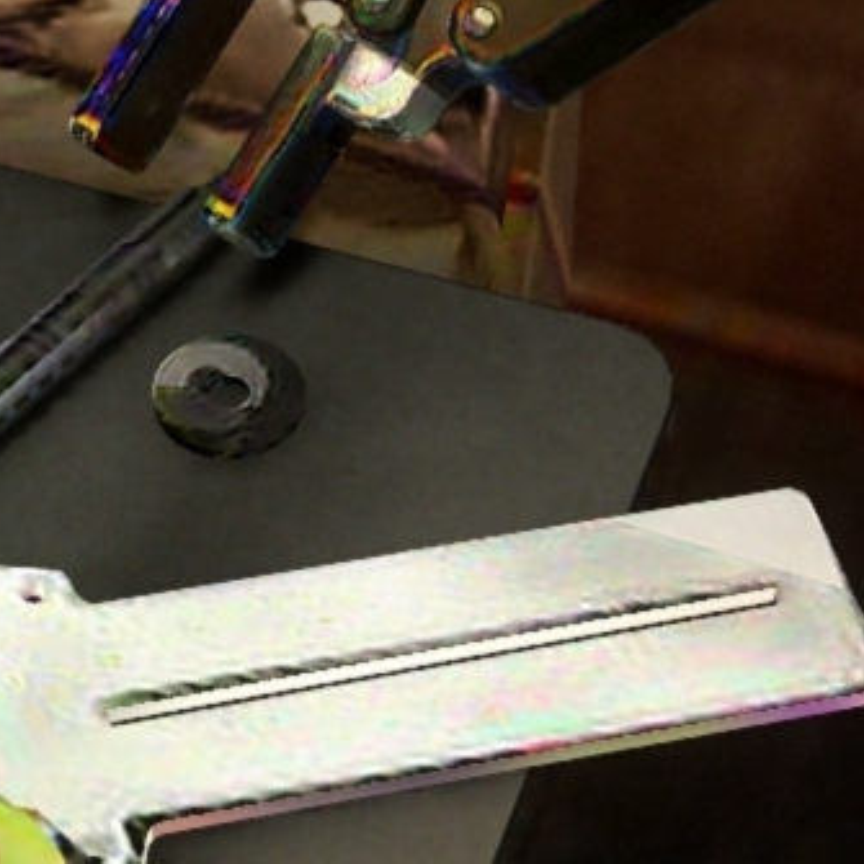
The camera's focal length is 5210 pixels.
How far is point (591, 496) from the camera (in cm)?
83.0
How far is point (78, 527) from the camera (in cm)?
82.9
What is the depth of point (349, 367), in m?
0.849
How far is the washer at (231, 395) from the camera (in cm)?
84.6
